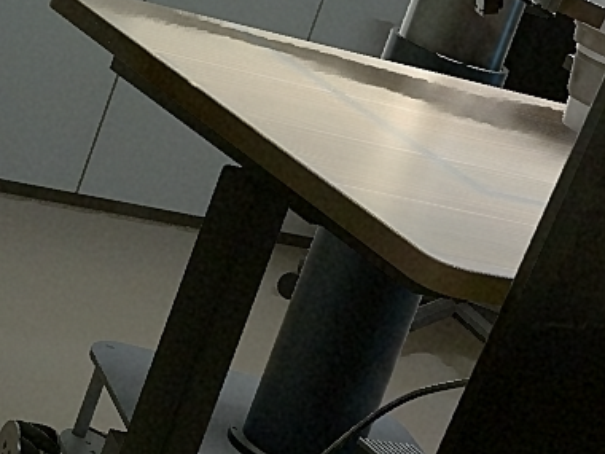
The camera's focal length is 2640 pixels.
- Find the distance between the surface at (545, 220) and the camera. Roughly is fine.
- Around 2.1 m.
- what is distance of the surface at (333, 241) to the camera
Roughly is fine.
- Around 3.3 m.
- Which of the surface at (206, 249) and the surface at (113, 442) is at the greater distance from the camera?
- The surface at (113, 442) is farther.
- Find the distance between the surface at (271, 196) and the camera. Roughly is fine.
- The camera is 2.3 m from the surface at (271, 196).
